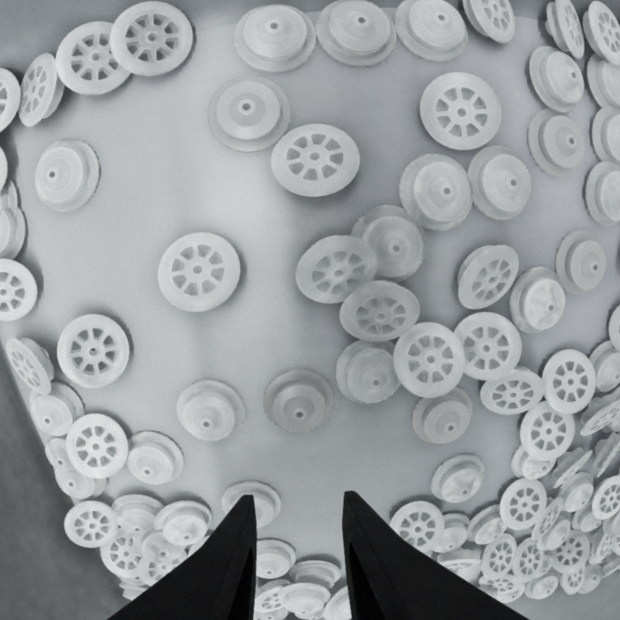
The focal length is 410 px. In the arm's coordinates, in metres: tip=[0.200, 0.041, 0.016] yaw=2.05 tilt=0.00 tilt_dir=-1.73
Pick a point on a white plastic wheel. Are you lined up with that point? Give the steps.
White plastic wheel: at (304, 395)
Where the gripper would land: (295, 421)
Offset right in the picture ≈ 0.004 m
Offset up in the picture ≈ 0.009 m
Picture right, in the arm's axes = (cos(yaw), sin(yaw)) = (cos(2.05), sin(2.05)) = (-0.461, 0.887)
Picture up, in the arm's axes = (-sin(yaw), cos(yaw)) = (-0.887, -0.461)
Move = offset right × picture right + offset up × picture up = 0.004 × (-0.461, 0.887) + 0.009 × (-0.887, -0.461) = (-0.010, -0.001) m
Goal = tip + move = (0.200, 0.041) + (-0.010, -0.001) = (0.190, 0.040) m
Distance to move = √((-0.010)² + (-0.001)²) = 0.010 m
Lined up (within 0.02 m)? 0.010 < 0.02, so yes
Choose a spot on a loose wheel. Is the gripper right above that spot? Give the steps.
Loose wheel: at (491, 351)
Where the gripper would land: (295, 421)
Offset right in the picture ≈ 0.076 m
Offset up in the picture ≈ 0.027 m
Picture right, in the arm's axes = (cos(yaw), sin(yaw)) = (cos(2.05), sin(2.05)) = (-0.461, 0.887)
Picture up, in the arm's axes = (-sin(yaw), cos(yaw)) = (-0.887, -0.461)
Move = offset right × picture right + offset up × picture up = 0.076 × (-0.461, 0.887) + 0.027 × (-0.887, -0.461) = (-0.059, 0.055) m
Goal = tip + move = (0.200, 0.041) + (-0.059, 0.055) = (0.141, 0.096) m
Distance to move = √((-0.059)² + 0.055²) = 0.081 m
Lined up (within 0.02 m)? 0.081 ≥ 0.02, so no
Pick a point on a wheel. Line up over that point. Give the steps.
Wheel: at (563, 373)
Where the gripper would land: (295, 421)
Offset right in the picture ≈ 0.119 m
Offset up in the picture ≈ 0.014 m
Picture right, in the arm's axes = (cos(yaw), sin(yaw)) = (cos(2.05), sin(2.05)) = (-0.461, 0.887)
Picture up, in the arm's axes = (-sin(yaw), cos(yaw)) = (-0.887, -0.461)
Move = offset right × picture right + offset up × picture up = 0.119 × (-0.461, 0.887) + 0.014 × (-0.887, -0.461) = (-0.067, 0.099) m
Goal = tip + move = (0.200, 0.041) + (-0.067, 0.099) = (0.133, 0.140) m
Distance to move = √((-0.067)² + 0.099²) = 0.120 m
Lined up to begin with (within 0.02 m)? 0.120 ≥ 0.02, so no
